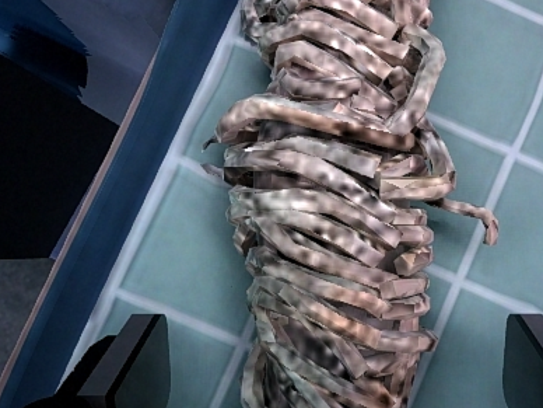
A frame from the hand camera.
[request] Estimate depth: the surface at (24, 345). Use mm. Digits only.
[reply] 195
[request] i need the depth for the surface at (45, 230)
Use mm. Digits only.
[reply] 604
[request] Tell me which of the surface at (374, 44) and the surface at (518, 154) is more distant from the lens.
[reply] surface at (518, 154)
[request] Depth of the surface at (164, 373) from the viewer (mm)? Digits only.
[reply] 152
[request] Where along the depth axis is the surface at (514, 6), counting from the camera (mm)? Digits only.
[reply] 184
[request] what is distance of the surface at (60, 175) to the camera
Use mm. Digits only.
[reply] 575
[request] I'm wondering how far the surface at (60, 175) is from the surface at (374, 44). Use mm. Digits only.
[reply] 466
